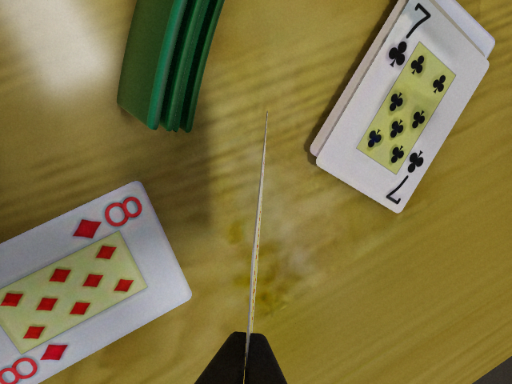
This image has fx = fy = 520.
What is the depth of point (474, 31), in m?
0.249
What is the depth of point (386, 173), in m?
0.249
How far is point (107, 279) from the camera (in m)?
0.211
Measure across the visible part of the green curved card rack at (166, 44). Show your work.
Physical size: about 2.9 cm
Edges: (125, 48), (204, 69)
Size in pixels = sqrt((204 - 125)^2 + (69 - 48)^2) = 82 px
